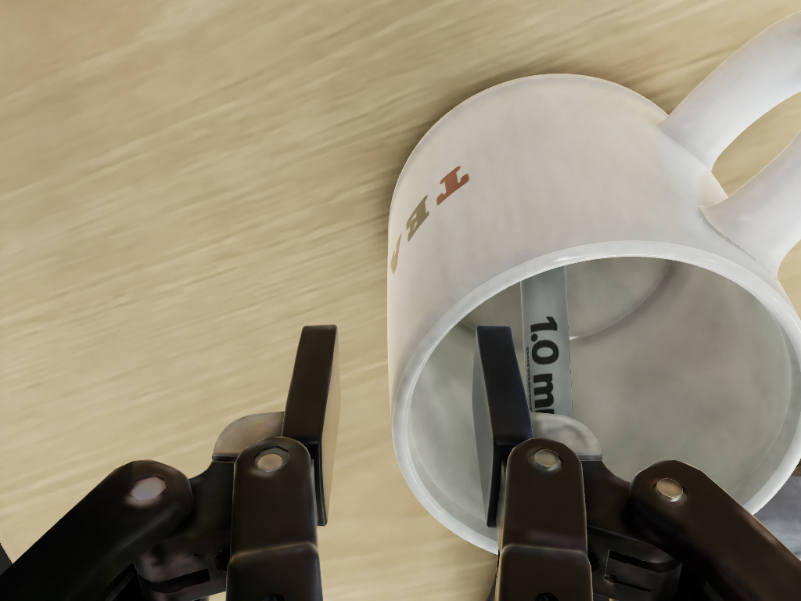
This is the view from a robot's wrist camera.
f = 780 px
Query: So is the spot at (268, 243) left of the fingers, or right of them?
Result: left
Query: So is the spot at (547, 331) left of the fingers, or right of them?
Result: right
Query: So is the spot at (30, 492) left of the fingers, or right of them?
Result: left
